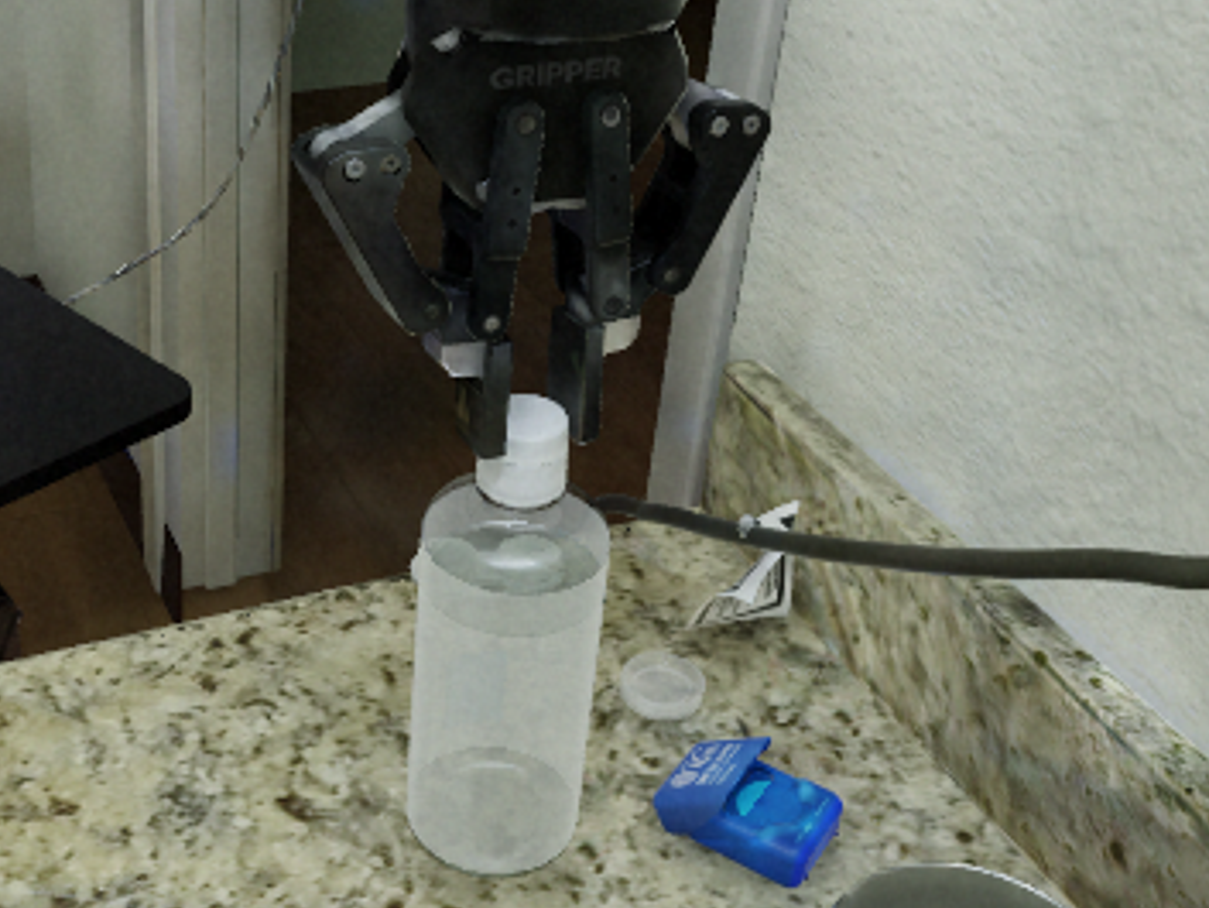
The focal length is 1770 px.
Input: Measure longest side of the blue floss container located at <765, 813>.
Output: Approx. 58mm.
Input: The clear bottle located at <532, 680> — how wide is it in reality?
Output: Approx. 56mm.
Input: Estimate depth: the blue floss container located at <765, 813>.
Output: Approx. 608mm.
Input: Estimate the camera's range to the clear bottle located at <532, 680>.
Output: Approx. 527mm.
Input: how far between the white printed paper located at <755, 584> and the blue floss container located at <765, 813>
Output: Approx. 80mm.
